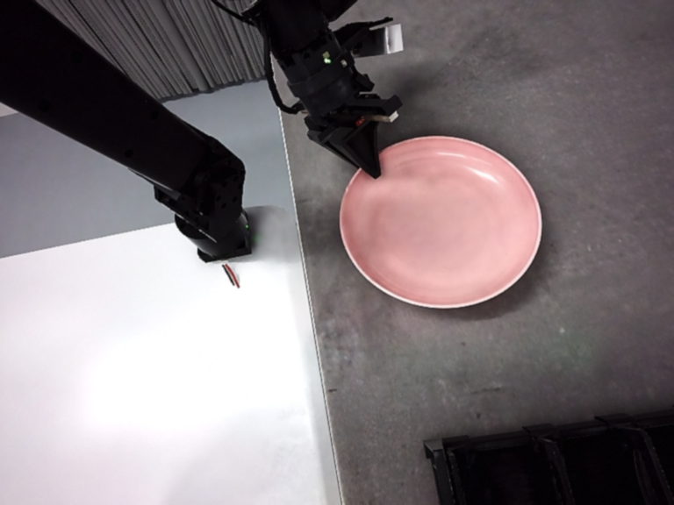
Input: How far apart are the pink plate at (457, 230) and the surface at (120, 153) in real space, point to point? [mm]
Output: That's roughly 312 mm.
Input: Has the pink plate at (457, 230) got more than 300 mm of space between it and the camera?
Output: Yep.
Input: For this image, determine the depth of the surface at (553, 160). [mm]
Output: It's roughly 462 mm from the lens.
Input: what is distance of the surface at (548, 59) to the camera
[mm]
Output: Around 511 mm.
